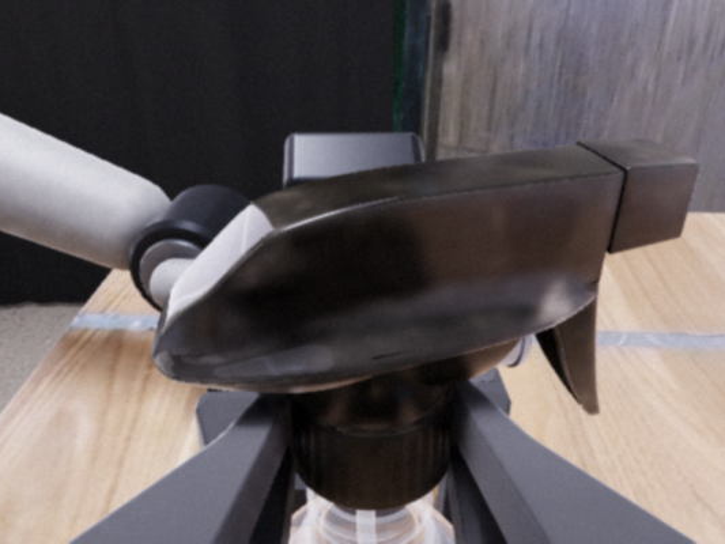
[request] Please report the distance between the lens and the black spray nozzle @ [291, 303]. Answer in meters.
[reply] Approximately 0.094 m
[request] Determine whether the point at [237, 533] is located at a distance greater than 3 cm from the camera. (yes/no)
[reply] Yes
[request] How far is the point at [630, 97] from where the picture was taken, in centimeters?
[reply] Approximately 173.2 cm
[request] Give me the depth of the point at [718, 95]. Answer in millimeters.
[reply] Approximately 1728 mm
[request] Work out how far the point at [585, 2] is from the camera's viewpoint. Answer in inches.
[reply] Approximately 63.6 in
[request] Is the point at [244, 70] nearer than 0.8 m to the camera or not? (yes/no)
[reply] No
